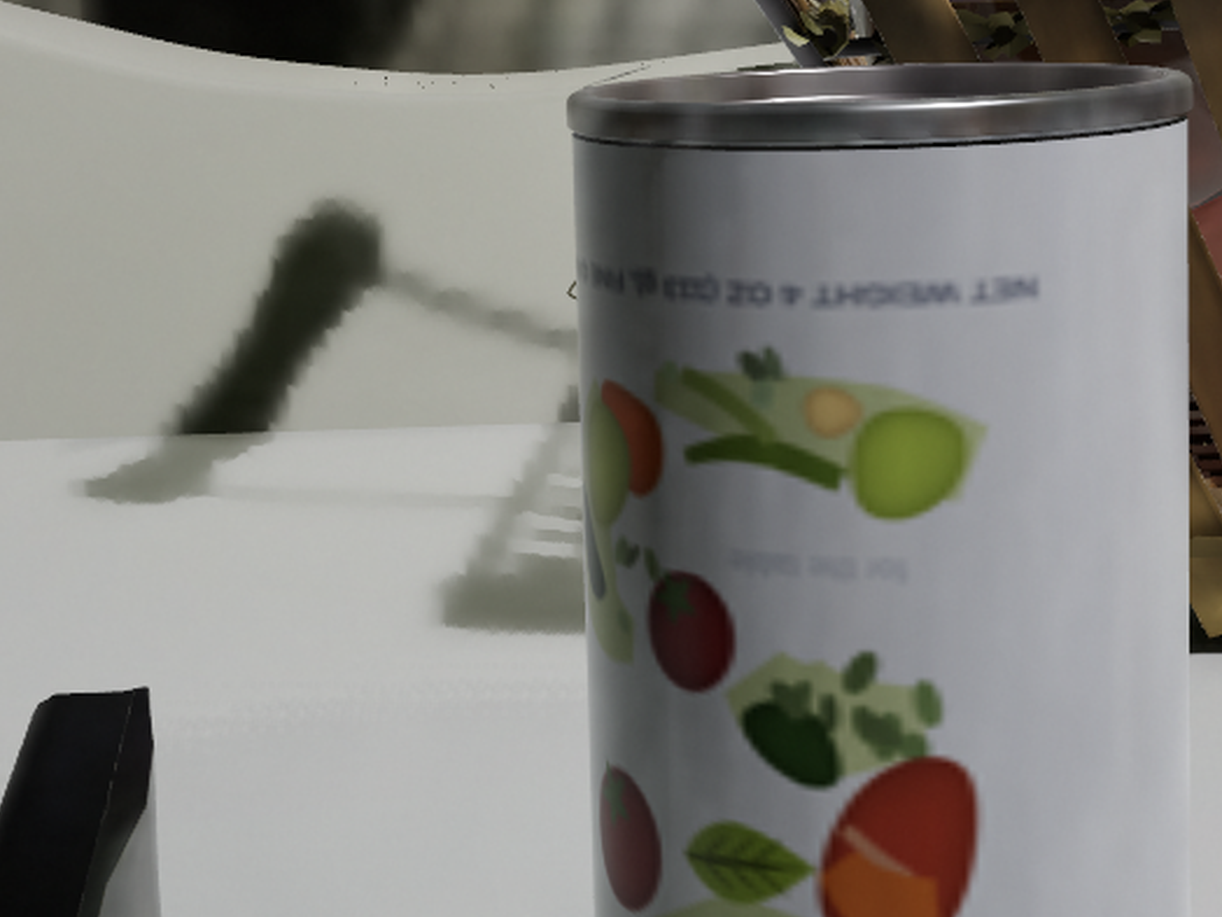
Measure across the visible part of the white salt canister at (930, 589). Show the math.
Real size ≈ 3.9 cm
Endpoints: (585, 589), (1189, 589)
Size in the image = 1189 - 585 = 604 px
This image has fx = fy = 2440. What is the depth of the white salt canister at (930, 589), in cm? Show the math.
Distance from the camera = focal length * real size / size in the image = 2440 * 3.9 / 604 = 15.8 cm
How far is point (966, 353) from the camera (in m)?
0.15
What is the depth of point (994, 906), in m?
0.15
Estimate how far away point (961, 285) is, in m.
0.15
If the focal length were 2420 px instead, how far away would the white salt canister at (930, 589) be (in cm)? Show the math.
Distance from the camera = focal length * real size / size in the image = 2420 * 3.9 / 604 = 15.6 cm
